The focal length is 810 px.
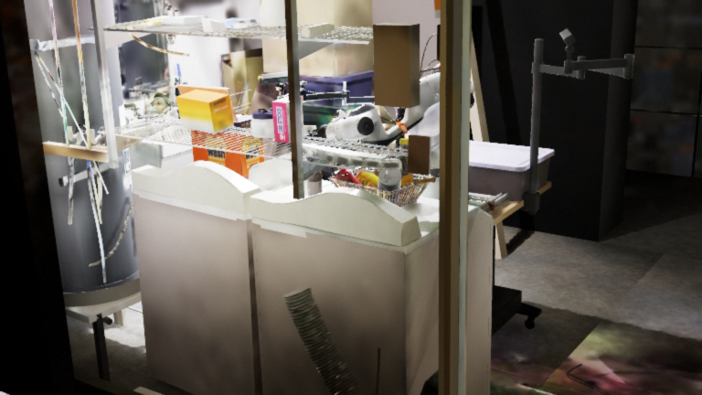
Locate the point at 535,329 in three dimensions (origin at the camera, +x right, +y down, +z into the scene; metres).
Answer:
(0.935, 0.670, 4.086)

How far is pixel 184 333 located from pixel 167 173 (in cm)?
68.9

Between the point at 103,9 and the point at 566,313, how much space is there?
107.72 inches

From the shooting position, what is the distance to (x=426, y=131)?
3.370m

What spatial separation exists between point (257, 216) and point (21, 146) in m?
0.970

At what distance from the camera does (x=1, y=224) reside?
329.4 cm

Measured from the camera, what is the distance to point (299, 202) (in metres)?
2.851

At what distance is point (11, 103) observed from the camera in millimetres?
3056

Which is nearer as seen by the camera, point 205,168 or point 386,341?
point 386,341

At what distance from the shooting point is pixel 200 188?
316.2 centimetres

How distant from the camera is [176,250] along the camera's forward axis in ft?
10.965

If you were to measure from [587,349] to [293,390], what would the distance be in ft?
5.071

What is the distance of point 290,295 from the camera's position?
2.782 m

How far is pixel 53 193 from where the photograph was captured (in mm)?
3405

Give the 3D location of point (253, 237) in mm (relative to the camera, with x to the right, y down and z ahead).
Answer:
(-368, 150, 3042)

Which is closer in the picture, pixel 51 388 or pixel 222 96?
pixel 222 96

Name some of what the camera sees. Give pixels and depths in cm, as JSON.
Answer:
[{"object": "basket", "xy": [418, 183], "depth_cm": 293.0}, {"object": "orange box", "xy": [193, 111], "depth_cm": 296.3}]

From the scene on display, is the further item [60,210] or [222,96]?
[60,210]
